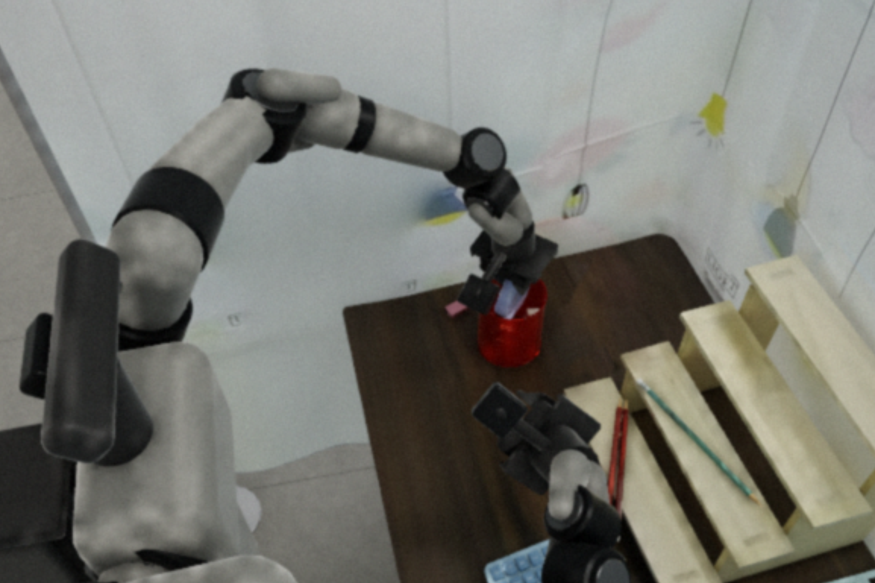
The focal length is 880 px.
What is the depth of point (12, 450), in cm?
77.0
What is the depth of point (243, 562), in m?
0.60
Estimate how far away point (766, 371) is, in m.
1.07
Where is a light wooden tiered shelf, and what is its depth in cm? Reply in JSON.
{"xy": [859, 381], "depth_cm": 98.1}
